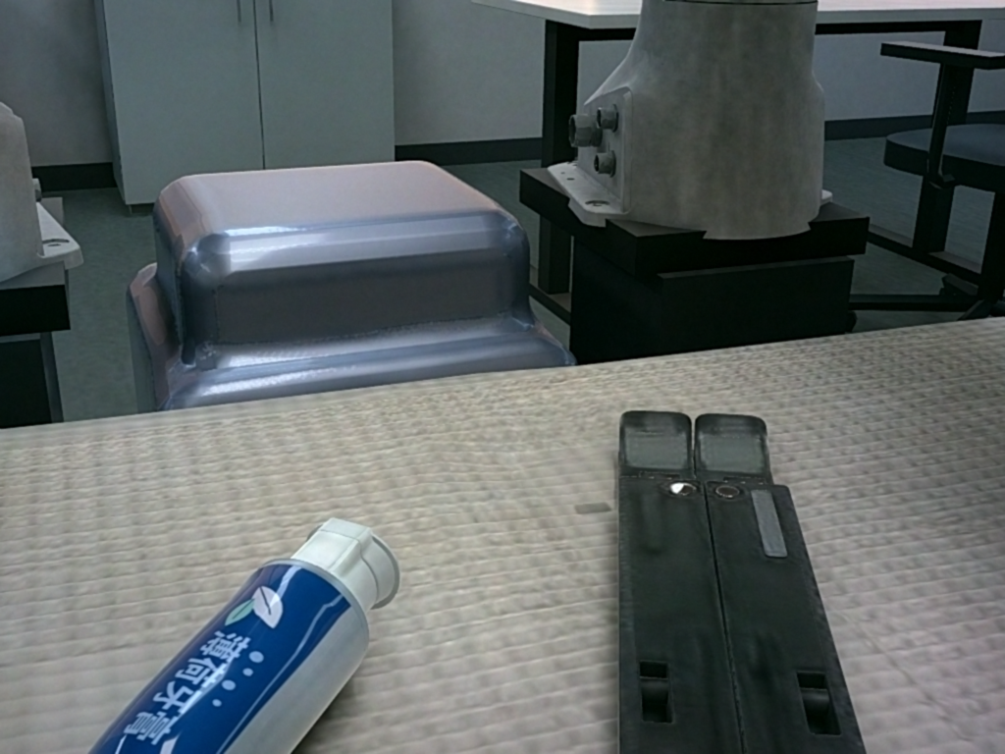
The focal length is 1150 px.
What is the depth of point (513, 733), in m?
0.31
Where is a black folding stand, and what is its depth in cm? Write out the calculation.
Pixel: (714, 599)
Endpoints: (618, 582), (816, 581)
Apparent span = √((816 - 618)² + (582 - 581)²) = 198 px
Physical span ≈ 6.1 cm
Distance from the camera = focal length × physical span / apparent span = 1150 × 6.1 / 198 = 35.4 cm
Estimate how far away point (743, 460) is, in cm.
45.3
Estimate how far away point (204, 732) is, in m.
0.26
